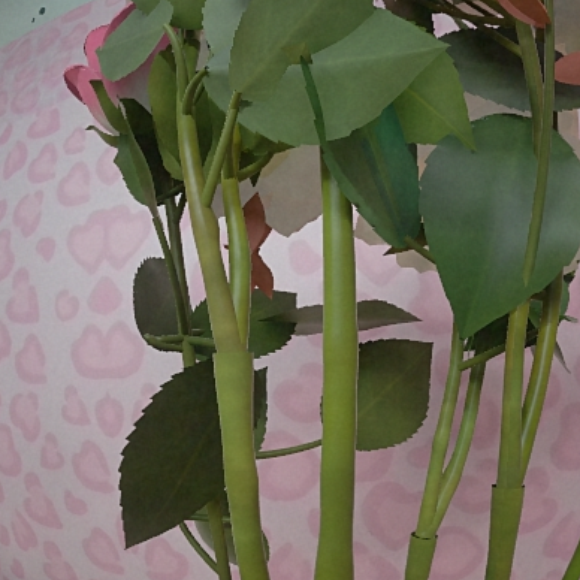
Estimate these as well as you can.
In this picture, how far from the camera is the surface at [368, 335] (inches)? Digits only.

14.6

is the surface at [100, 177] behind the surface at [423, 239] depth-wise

Yes.

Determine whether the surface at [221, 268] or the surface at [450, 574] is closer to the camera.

surface at [221, 268]

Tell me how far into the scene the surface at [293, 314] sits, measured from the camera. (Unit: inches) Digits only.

4.8

